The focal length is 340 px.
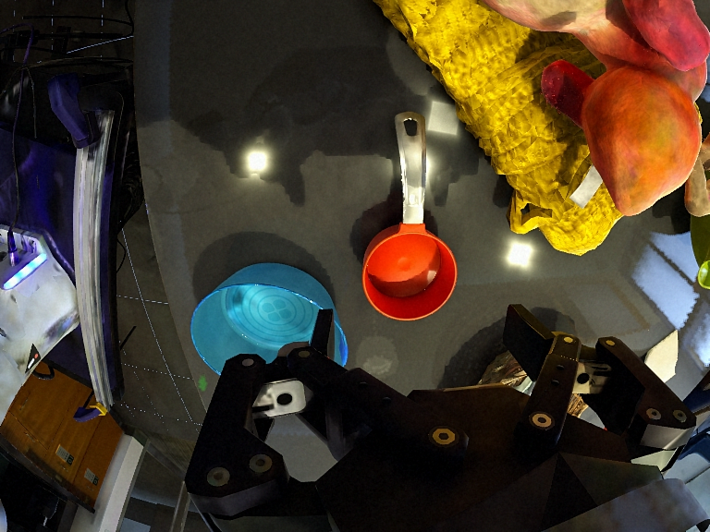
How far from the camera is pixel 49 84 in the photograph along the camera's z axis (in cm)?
16.8

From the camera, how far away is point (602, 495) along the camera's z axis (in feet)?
0.092

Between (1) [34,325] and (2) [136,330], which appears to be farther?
(2) [136,330]

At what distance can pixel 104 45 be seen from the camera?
2.652ft

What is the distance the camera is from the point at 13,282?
0.247 metres

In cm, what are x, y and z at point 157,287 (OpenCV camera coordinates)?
(-94.4, 10.4, 141.7)

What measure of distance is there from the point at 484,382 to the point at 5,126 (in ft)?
2.099

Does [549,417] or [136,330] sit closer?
[549,417]

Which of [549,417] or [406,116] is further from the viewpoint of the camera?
[406,116]

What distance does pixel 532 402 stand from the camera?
0.074m

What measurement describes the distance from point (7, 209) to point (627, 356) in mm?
620

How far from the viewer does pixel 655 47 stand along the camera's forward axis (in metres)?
0.068

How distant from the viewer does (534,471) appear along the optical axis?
0.118 feet

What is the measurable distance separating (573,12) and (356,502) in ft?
0.574

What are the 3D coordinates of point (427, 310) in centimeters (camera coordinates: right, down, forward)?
(5.0, 3.1, 22.6)

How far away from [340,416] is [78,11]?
1595 millimetres

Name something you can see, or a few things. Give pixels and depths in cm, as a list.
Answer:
- red measuring cup (403, 284): 24.9 cm

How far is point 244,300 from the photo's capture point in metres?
0.270
